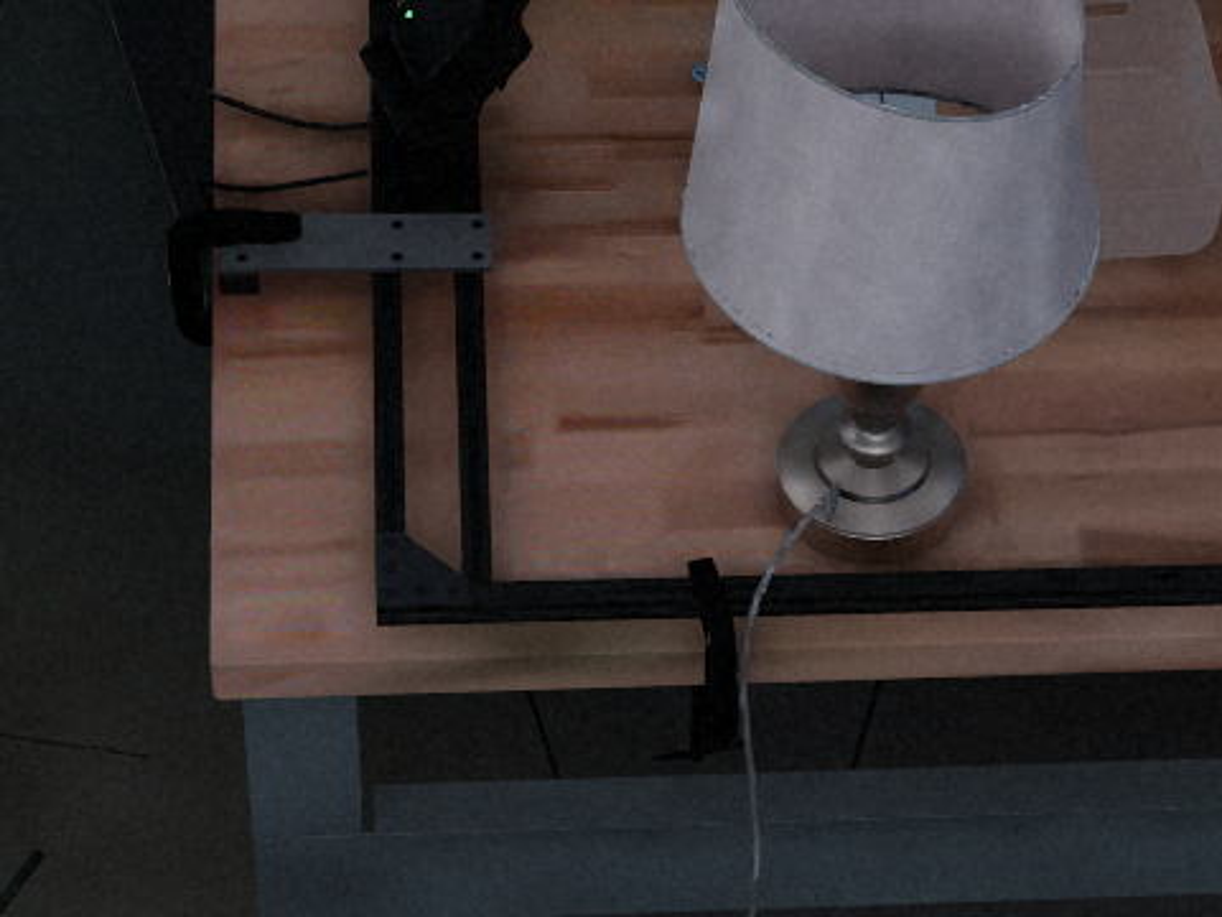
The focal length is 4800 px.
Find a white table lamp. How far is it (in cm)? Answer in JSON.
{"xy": [938, 263], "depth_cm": 285.4}
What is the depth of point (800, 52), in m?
3.04
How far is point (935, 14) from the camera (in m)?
3.02
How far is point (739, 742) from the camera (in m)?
3.27
